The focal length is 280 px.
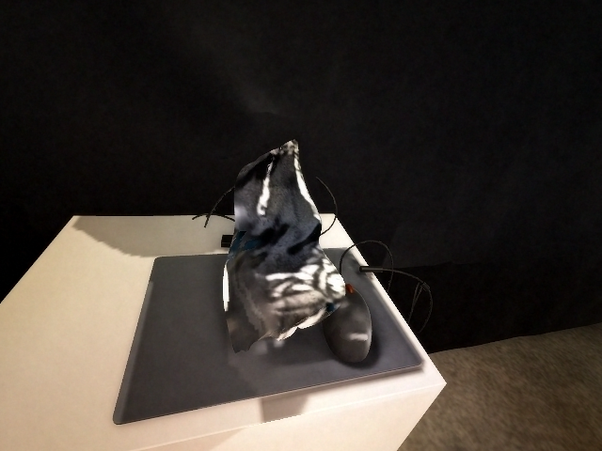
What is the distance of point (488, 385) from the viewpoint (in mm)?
1019

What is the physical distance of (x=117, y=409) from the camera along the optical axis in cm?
24.2

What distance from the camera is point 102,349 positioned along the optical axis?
0.289m

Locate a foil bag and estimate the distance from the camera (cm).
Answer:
(287,272), 35.0 cm

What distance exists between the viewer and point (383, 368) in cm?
30.8

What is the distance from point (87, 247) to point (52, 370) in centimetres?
20.1

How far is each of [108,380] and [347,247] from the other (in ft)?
1.235

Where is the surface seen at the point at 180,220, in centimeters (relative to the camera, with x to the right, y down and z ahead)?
(-22.2, -0.9, 50.9)

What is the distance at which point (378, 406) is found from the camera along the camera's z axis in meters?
0.296

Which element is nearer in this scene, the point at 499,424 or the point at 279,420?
the point at 279,420

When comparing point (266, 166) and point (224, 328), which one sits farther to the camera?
point (266, 166)

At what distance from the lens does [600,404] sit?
1015 millimetres

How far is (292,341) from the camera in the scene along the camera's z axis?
322 mm

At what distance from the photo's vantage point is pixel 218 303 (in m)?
0.353

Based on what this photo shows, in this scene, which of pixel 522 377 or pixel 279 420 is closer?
pixel 279 420

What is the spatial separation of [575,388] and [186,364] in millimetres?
1475

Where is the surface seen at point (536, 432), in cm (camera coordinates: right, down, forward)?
(76.6, 67.4, 90.1)

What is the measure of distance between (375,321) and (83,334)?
0.339 m

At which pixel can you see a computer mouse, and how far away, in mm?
(343, 332), 310 mm
